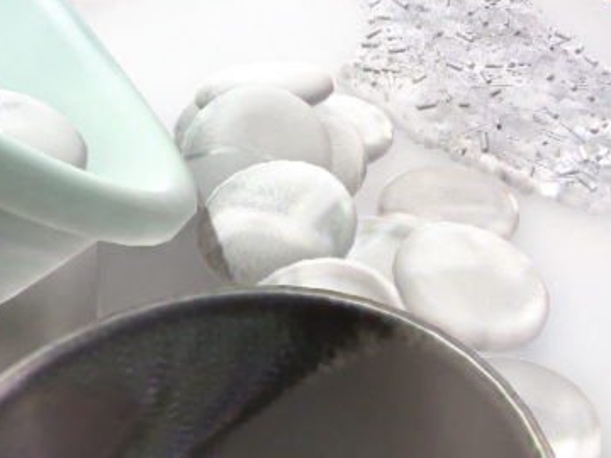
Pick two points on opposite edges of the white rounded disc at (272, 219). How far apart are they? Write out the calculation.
Physical size ≈ 4.5 cm
Opposite edges: (197, 241), (350, 197)
Apparent size = √((350 - 197)² + (241 - 197)²) = 159 px
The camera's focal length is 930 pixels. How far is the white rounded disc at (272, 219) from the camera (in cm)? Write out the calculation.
Depth = focal length · physical size / apparent size = 930 · 4.5 / 159 = 26.3 cm
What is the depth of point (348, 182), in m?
0.30
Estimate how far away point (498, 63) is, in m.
0.37
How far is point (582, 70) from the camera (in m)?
0.38
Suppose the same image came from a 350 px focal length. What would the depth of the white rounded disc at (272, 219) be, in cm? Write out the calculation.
Depth = focal length · physical size / apparent size = 350 · 4.5 / 159 = 9.9 cm
